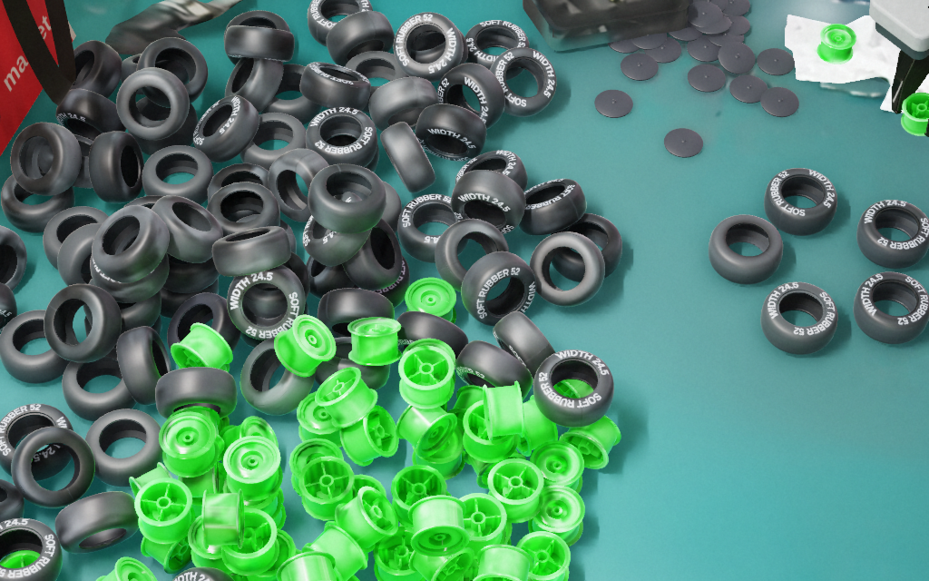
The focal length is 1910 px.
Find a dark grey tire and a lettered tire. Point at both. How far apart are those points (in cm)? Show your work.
Dark grey tire: pixel (529, 61), depth ≈ 139.9 cm
Lettered tire: pixel (778, 209), depth ≈ 131.1 cm
Difference in the image plane ≈ 20.2 cm
Depth difference = 139.9 - 131.1 = 8.8 cm
Total distance = sqrt(difference in the image plane^2 + depth difference^2) = sqrt(20.2^2 + 8.8^2) = 22.0 cm
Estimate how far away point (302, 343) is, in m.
1.186
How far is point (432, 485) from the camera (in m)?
1.157
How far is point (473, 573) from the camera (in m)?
1.137
